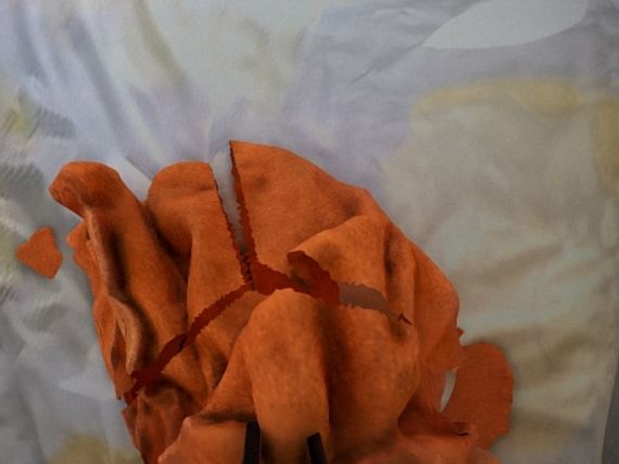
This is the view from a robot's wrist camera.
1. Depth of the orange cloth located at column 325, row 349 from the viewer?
Approx. 5.6 inches
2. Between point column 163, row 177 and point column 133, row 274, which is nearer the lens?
Point column 133, row 274
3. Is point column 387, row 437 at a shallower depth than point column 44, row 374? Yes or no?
Yes
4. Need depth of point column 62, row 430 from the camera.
Approx. 10.9 inches
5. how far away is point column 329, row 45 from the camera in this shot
Approx. 12.3 inches
